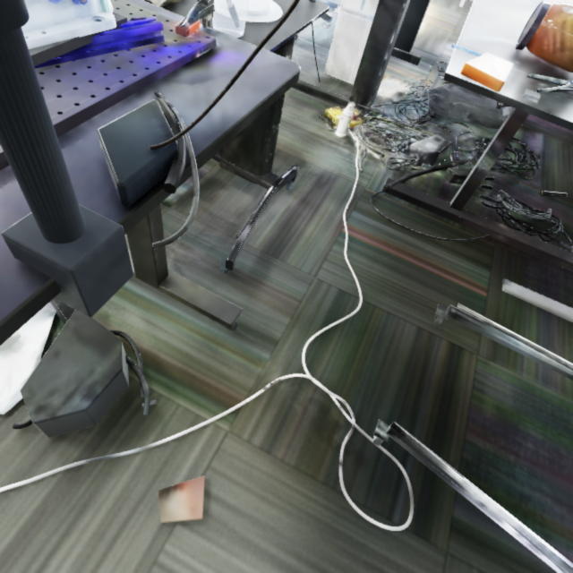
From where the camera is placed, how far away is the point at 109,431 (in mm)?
974

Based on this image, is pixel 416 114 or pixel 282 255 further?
pixel 416 114

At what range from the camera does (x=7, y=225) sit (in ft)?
1.147

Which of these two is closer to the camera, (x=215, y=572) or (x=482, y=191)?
(x=215, y=572)

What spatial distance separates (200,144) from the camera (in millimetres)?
469

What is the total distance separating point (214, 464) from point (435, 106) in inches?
80.60

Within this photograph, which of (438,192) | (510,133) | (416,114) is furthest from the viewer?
(416,114)

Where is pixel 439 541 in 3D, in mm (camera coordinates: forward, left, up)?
(955, -376, -627)

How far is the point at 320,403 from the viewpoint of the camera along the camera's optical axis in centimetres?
111.3

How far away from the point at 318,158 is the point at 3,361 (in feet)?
4.734

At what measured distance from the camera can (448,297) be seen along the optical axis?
1.443m

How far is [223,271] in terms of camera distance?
4.308 ft

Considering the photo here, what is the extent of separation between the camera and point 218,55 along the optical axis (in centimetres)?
61.4

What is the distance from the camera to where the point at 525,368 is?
1312 mm

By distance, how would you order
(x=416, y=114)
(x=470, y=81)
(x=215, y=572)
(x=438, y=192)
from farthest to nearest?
1. (x=416, y=114)
2. (x=438, y=192)
3. (x=470, y=81)
4. (x=215, y=572)

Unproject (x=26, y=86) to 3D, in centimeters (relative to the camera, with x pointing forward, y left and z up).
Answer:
(22.1, 14.8, 11.4)

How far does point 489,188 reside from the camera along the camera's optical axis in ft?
6.130

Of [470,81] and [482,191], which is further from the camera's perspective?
[482,191]

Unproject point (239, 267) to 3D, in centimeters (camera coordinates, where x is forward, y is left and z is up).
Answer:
(135.7, 16.4, 6.7)

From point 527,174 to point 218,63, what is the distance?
2.047 meters

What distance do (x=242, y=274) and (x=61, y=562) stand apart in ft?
2.869

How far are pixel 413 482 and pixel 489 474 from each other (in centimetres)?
23.1

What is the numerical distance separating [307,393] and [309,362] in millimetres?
100
